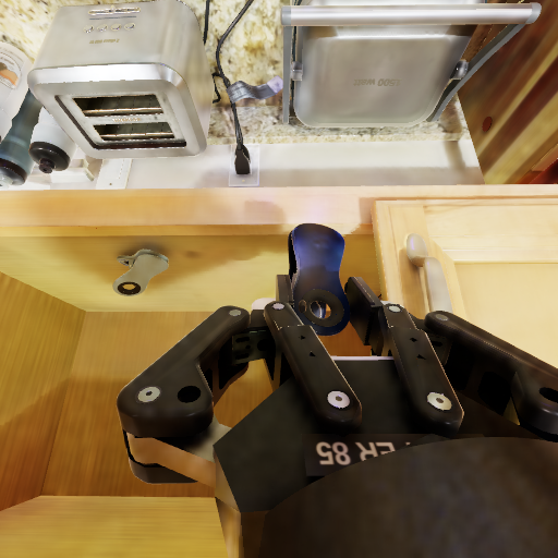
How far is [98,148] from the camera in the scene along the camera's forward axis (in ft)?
2.00

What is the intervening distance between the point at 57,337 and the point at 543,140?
807 millimetres

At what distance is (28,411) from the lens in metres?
0.43

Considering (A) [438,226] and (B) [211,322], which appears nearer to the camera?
(B) [211,322]

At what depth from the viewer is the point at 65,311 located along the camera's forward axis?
0.51m

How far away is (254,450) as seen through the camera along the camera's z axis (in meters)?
0.07

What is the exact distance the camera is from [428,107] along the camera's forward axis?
22.73 inches

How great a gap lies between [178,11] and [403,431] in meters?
0.69

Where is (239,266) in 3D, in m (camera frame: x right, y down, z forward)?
(-0.049, -0.015, 0.373)

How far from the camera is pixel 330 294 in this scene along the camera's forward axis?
0.540 ft

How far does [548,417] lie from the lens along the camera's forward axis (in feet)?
0.27

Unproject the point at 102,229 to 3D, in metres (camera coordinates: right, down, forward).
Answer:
(-0.167, -0.047, 0.289)

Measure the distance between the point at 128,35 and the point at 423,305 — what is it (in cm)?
60.3

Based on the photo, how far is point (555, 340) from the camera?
220 mm

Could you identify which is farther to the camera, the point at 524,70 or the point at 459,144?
the point at 459,144

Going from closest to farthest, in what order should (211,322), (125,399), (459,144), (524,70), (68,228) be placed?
(125,399), (211,322), (68,228), (524,70), (459,144)

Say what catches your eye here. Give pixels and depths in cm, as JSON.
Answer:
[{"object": "silver toaster", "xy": [125, 70], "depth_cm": 46.6}, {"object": "clamp", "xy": [140, 266], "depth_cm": 32.0}, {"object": "black plug", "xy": [241, 160], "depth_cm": 63.6}]

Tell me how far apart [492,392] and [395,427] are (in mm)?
63
